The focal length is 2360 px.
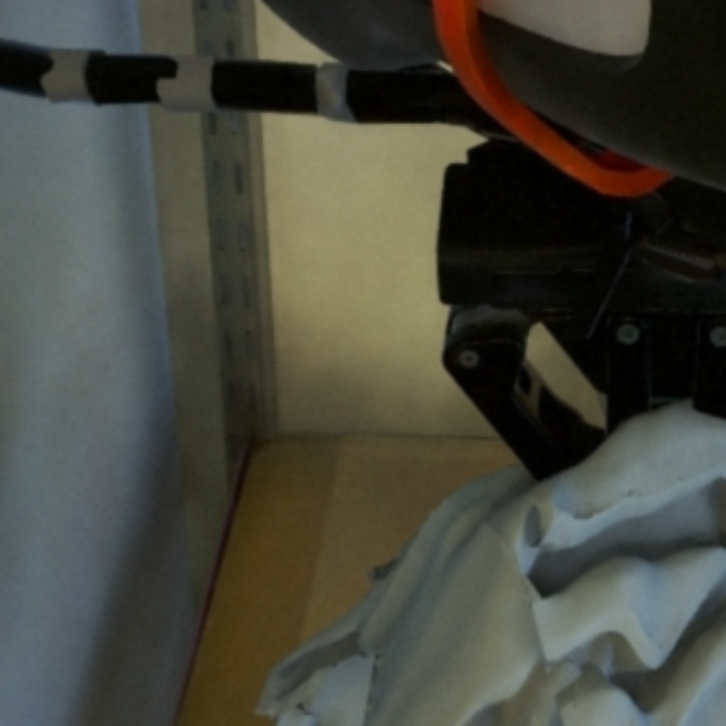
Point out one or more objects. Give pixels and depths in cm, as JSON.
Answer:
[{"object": "light grey cloth", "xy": [577, 641], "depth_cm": 62.9}]

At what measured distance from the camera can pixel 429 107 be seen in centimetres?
39.2

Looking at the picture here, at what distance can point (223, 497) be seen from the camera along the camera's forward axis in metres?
1.295

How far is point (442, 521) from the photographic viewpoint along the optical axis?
69.9cm

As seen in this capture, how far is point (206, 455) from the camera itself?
128.1cm

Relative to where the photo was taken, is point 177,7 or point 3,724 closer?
point 3,724

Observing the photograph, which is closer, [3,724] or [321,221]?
[3,724]

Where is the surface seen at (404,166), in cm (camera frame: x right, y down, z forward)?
(2.1, -9.7, 117.4)

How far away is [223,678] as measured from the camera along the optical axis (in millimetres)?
1067

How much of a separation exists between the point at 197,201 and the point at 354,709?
0.485m

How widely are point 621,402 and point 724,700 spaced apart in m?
0.087

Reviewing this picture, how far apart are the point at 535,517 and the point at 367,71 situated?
263mm

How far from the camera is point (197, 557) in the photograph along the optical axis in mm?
1319

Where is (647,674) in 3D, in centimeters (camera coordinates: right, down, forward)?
(7.9, 8.6, 64.7)

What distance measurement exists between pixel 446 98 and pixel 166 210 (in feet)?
2.691

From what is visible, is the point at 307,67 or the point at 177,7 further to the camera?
the point at 177,7

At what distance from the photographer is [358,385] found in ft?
4.089

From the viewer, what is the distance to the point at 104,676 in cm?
110.9
